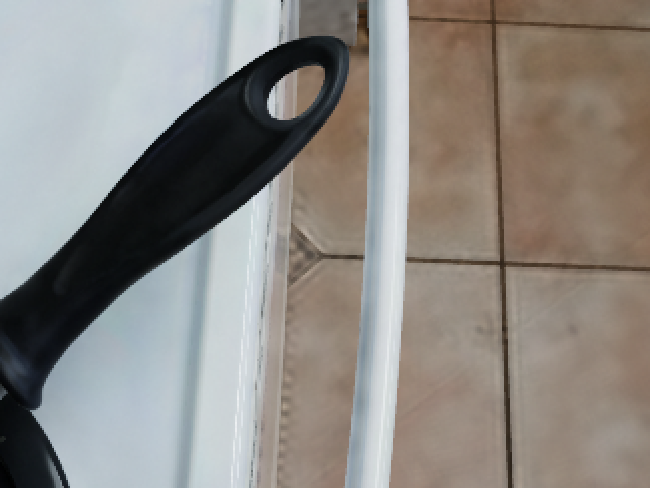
Say whether pixel [153, 282] is located less than 0.18m from the camera that shot this. (yes/no) Answer: no
Where along the depth axis is pixel [358, 189], counting from the camera, in meters? A rough figure will do. Number only. Answer: 1.4
Give the depth of pixel [500, 470] relative to the camera. Measure in meters. A rough figure will do. Number only. Answer: 1.3
Camera-to-pixel [574, 213] range, in meters? A rough figure will do. Number only. Answer: 1.4
